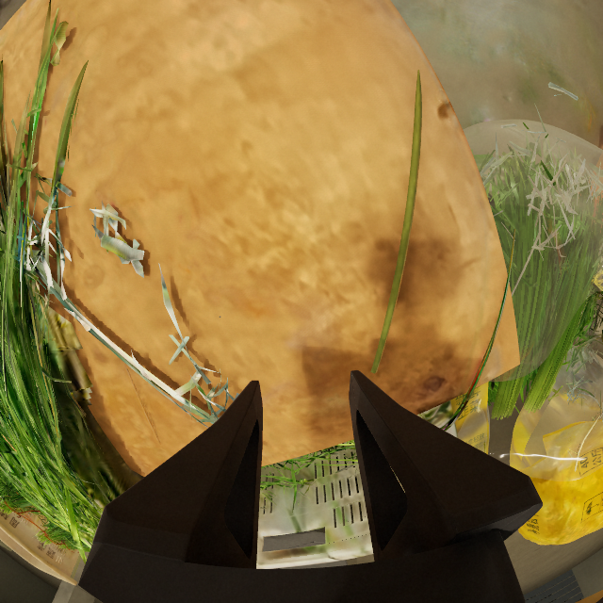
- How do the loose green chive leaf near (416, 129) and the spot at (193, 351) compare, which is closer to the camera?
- That would be the loose green chive leaf near (416, 129).
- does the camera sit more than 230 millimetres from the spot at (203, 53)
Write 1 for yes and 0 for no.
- 0
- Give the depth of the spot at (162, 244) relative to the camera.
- I'd estimate 14.9 centimetres.
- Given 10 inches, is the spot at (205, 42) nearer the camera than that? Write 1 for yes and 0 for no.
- 1
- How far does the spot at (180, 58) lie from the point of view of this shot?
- About 11.4 centimetres.
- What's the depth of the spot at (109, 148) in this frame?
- About 13.0 centimetres from the camera.
